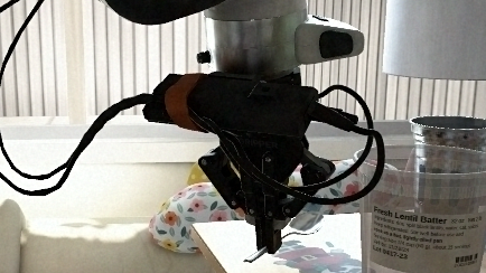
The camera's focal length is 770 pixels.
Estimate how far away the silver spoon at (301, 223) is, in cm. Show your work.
Actual size ≈ 3.9 cm
Endpoints: (288, 226), (324, 220)
Size in the image = √((324 - 288)² + (226 - 220)²) = 36 px
Depth = focal length · actual size / size in the image = 770 · 3.9 / 36 = 83.4 cm
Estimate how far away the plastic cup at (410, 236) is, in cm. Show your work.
Actual size ≈ 9.6 cm
Endpoints: (360, 225), (483, 253)
Size in the image = √((483 - 360)² + (253 - 225)²) = 126 px
Depth = focal length · actual size / size in the image = 770 · 9.6 / 126 = 58.7 cm
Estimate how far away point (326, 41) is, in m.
0.641
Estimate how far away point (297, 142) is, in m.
0.671
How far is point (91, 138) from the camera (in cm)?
62.9
